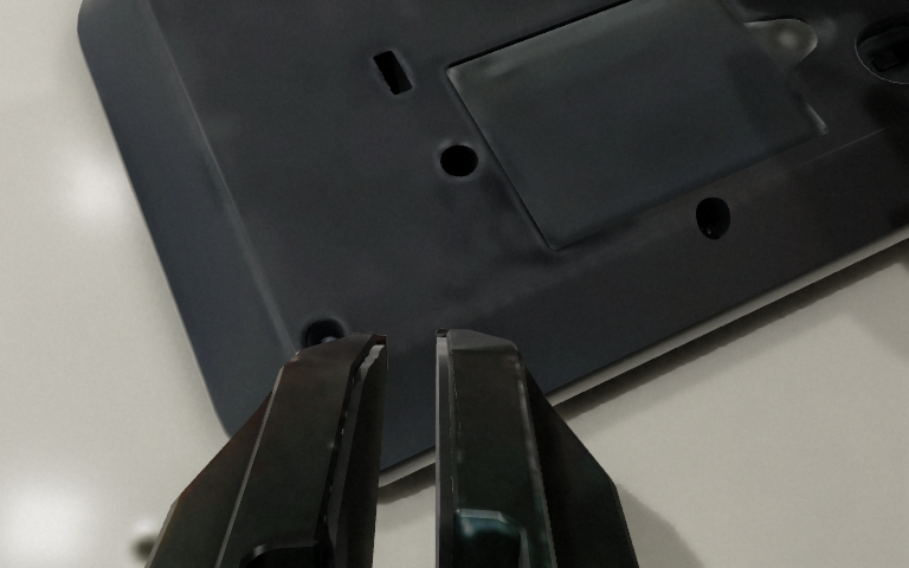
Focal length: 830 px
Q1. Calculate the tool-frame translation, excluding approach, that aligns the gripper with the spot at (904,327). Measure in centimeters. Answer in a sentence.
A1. In the gripper frame, pointing the fingers straight at the spot at (904,327) calls for a shift of 9.4 centimeters right and 2.1 centimeters down.

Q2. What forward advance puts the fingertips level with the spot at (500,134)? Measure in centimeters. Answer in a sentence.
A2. Along the gripper's pointing direction, the spot at (500,134) lies ahead of the fingertips by 5.3 centimeters.

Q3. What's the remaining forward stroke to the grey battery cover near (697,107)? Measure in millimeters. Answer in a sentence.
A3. Ignoring sideways offset, the grey battery cover near (697,107) is ahead of the fingertips along the approach axis by 59 millimeters.

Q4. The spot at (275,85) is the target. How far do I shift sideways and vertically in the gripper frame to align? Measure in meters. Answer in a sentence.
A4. The in-plane displacement from the gripper axis to the spot at (275,85) amounts to 0.030 meters left and 0.024 meters up.

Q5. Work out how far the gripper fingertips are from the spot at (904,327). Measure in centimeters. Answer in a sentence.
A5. The distance from the fingertips to the spot at (904,327) is 10.7 centimeters.

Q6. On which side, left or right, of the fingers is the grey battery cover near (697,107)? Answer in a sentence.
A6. Measured against the claw, the grey battery cover near (697,107) lies right.

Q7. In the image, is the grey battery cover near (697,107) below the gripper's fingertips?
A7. No.

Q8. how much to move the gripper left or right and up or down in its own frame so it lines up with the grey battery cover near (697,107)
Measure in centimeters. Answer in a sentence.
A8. To center the grey battery cover near (697,107) on the tool axis, the gripper moves 5.2 centimeters right and 2.0 centimeters up.

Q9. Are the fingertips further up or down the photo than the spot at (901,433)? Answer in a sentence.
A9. In the photo, the fingertips appear further up.

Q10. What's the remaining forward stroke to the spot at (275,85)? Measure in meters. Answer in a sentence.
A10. For the fingertips to be even with the spot at (275,85), the arm must advance 0.062 meters.

